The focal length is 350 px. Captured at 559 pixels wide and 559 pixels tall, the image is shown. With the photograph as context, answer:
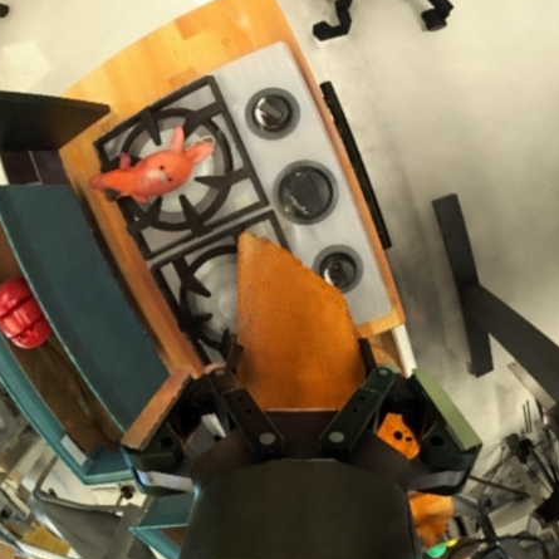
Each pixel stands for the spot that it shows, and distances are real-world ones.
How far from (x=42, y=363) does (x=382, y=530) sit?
30.9cm

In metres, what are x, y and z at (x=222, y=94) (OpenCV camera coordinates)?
(-0.054, -0.170, 0.291)

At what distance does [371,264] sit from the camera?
333mm

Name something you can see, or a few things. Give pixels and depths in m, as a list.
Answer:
- red toy (23, 313): 0.208 m
- stove knob (294, 192): 0.296 m

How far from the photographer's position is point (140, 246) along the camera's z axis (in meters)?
0.328

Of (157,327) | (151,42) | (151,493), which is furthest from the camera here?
(157,327)

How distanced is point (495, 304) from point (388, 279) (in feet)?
1.892

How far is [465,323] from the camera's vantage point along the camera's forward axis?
943 millimetres

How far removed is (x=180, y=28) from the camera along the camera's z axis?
0.282 meters

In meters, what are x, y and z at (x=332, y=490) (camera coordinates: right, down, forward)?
(0.012, 0.051, 0.074)

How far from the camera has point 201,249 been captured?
33.8cm

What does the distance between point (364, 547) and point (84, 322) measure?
9.99 inches

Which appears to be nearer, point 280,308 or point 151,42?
point 280,308

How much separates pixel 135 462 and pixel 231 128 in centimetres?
26.8

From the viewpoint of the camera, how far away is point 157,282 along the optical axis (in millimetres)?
337

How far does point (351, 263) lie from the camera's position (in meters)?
0.322

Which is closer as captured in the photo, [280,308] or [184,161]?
[280,308]

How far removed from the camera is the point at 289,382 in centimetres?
18.8
